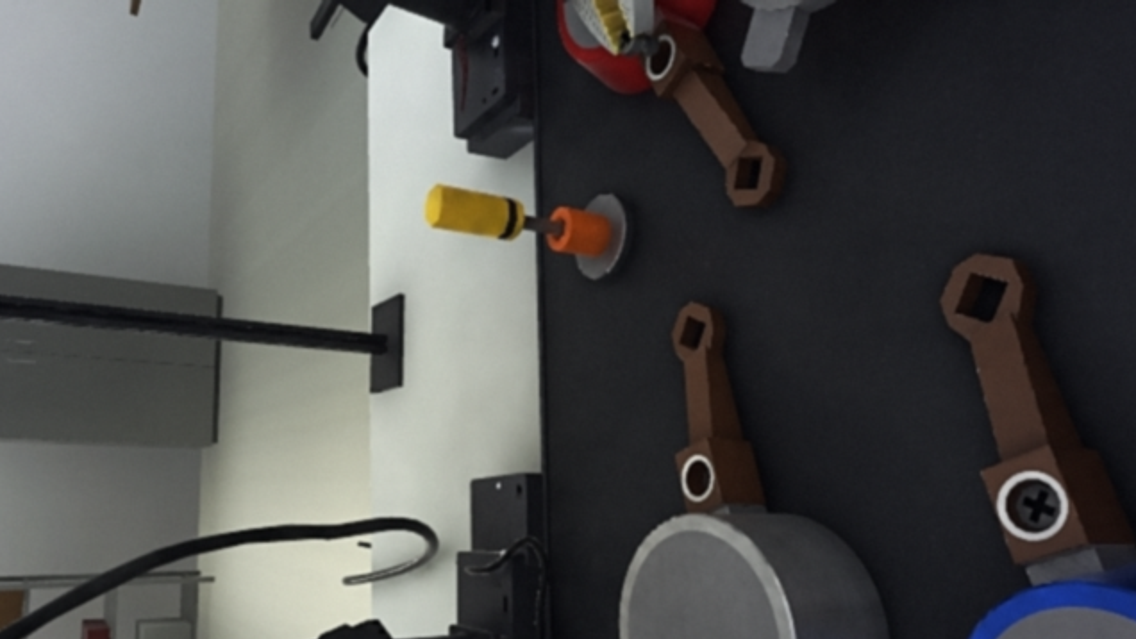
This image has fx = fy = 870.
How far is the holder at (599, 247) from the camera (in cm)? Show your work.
Physical span ≈ 5.1 cm
Edge pixels: (557, 251), (633, 226)
Apparent span = sqrt((633 - 557)^2 + (251 - 226)^2) = 80 px
Depth = focal length * physical span / apparent span = 870 * 5.1 / 80 = 55.5 cm
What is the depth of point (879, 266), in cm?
40.2
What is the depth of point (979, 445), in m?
0.36
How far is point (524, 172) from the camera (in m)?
0.73
